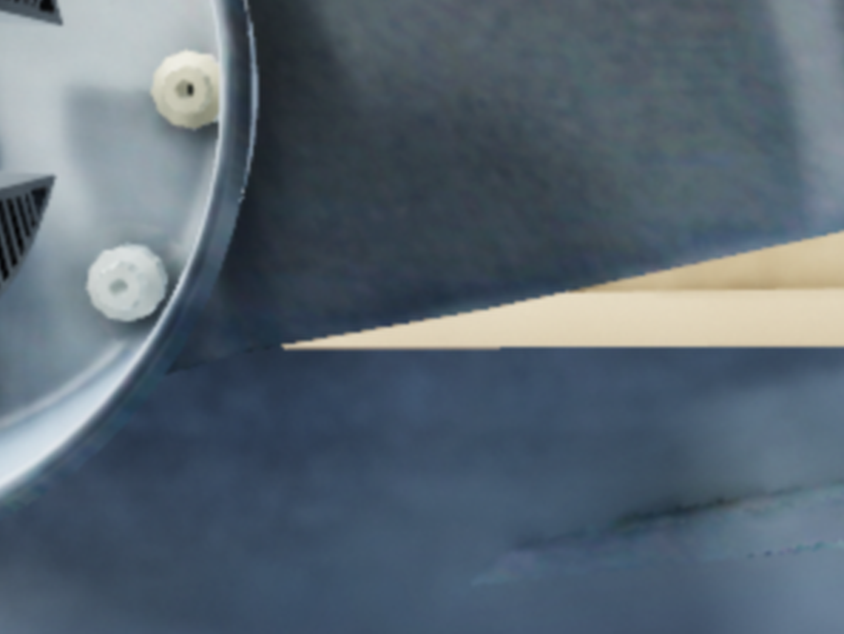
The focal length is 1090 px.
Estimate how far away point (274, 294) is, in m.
0.218
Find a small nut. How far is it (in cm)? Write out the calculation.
Location: (132, 268)
Edge pixels: (88, 282), (167, 282)
Size in the image = 167 − 88 = 79 px
Physical size ≈ 1.5 cm
Distance = focal length × physical size ÷ size in the image = 1090 × 1.5 ÷ 79 = 20.7 cm
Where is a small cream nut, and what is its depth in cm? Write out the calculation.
Location: (169, 89)
Edge pixels: (186, 51), (186, 127)
Size in the image = 127 − 51 = 76 px
Physical size ≈ 1.4 cm
Distance = focal length × physical size ÷ size in the image = 1090 × 1.4 ÷ 76 = 20.1 cm
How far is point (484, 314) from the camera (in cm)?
63.5
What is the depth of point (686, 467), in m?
0.312
